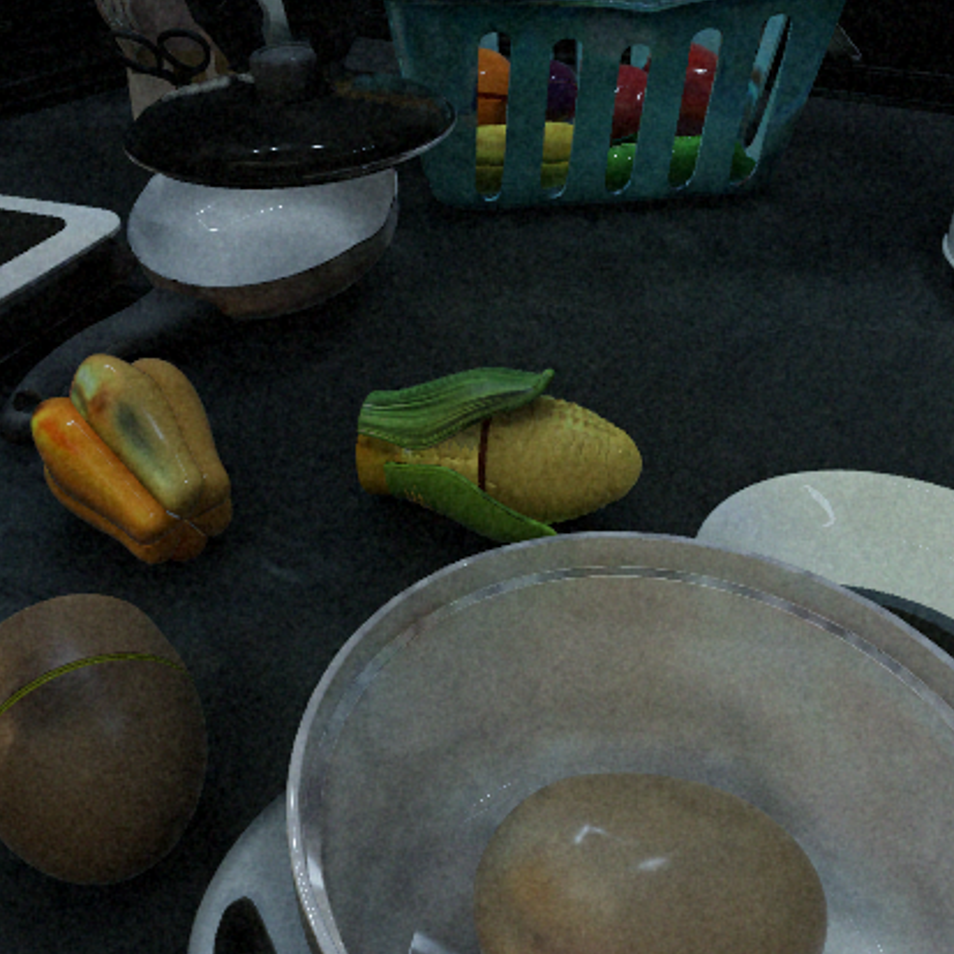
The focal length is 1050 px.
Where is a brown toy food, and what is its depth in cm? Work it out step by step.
Location: (56, 751)
Edge pixels: (20, 612), (148, 868)
Apparent size = sqrt((148 - 20)^2 + (868 - 612)^2) = 286 px
Actual size ≈ 5.6 cm
Depth = focal length * actual size / apparent size = 1050 * 5.6 / 286 = 20.6 cm
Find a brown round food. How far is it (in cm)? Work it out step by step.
Location: (668, 881)
Edge pixels: (471, 913), (826, 913)
Apparent size = 826 - 471 = 355 px
Actual size ≈ 5.8 cm
Depth = focal length * actual size / apparent size = 1050 * 5.8 / 355 = 17.2 cm
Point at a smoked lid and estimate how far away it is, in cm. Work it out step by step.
Location: (317, 125)
Edge pixels: (124, 131), (447, 99)
Apparent size = sqrt((447 - 124)^2 + (131 - 99)^2) = 325 px
Actual size ≈ 11.5 cm
Depth = focal length * actual size / apparent size = 1050 * 11.5 / 325 = 37.2 cm
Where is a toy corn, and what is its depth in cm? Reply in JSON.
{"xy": [479, 504], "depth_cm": 28.4}
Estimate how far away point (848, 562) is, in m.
0.286
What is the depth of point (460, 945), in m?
0.197
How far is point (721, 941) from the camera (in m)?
0.161
